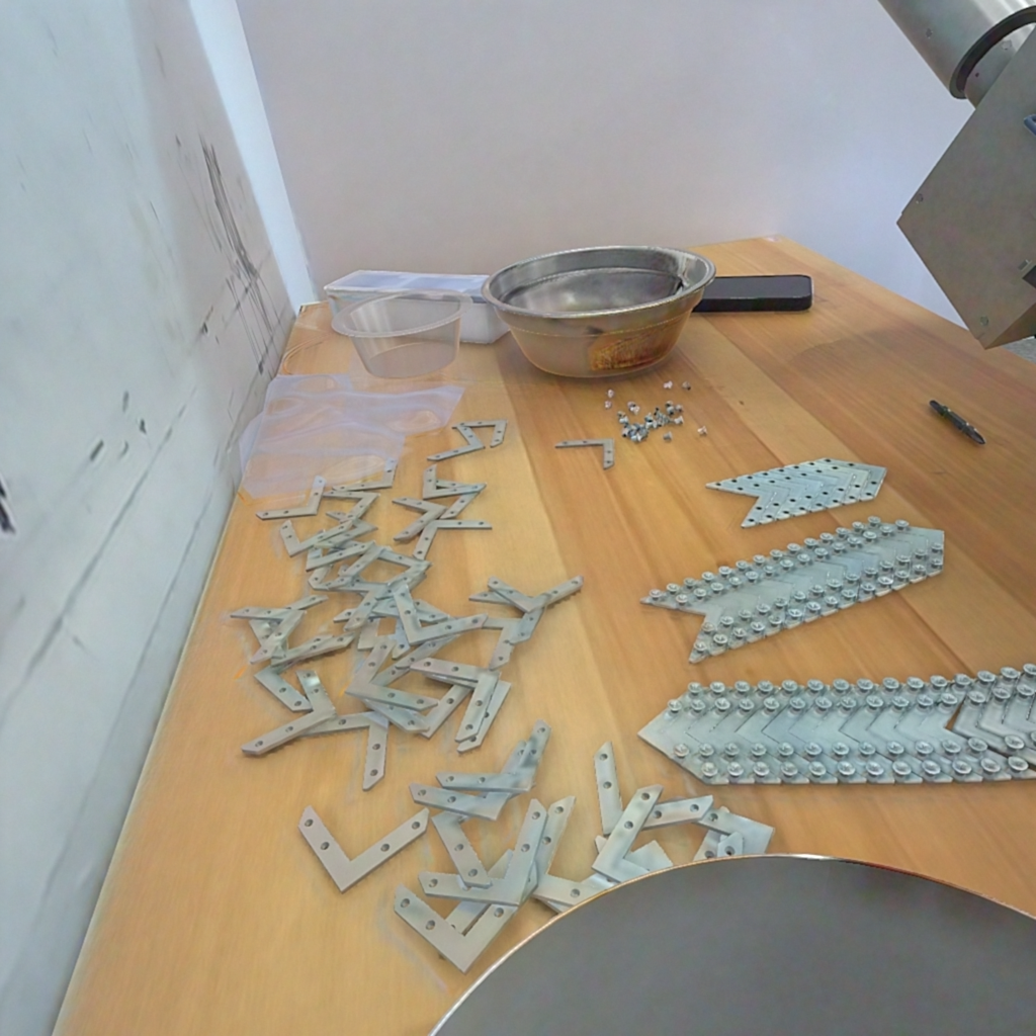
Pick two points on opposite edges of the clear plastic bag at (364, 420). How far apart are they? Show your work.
True size ≈ 16.7 cm
Edge pixels: (239, 441), (456, 405)
Size in pixels = √((456 − 239)² + (441 − 405)²) = 220 px
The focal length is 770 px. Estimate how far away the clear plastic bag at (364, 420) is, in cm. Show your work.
Depth = focal length × true size ÷ size in pixels = 770 × 16.7 ÷ 220 = 58.5 cm
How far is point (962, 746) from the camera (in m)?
0.302
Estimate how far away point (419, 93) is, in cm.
83.2
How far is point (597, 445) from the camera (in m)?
0.546
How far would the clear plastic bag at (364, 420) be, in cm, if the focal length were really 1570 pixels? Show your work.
Depth = focal length × true size ÷ size in pixels = 1570 × 16.7 ÷ 220 = 119.2 cm
